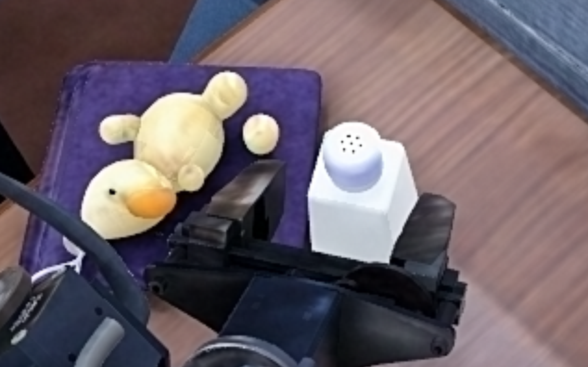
* **estimated depth of the yellow duck at (x=193, y=123):** 503mm.
* **the point at (x=28, y=73) depth (from camera):** 1405mm.
* **camera-to-point at (x=273, y=204) distance:** 464mm.
* **straight-line distance the yellow duck at (x=193, y=123) to the point at (x=451, y=275):** 129mm.
* **the point at (x=453, y=275) camera range:** 425mm.
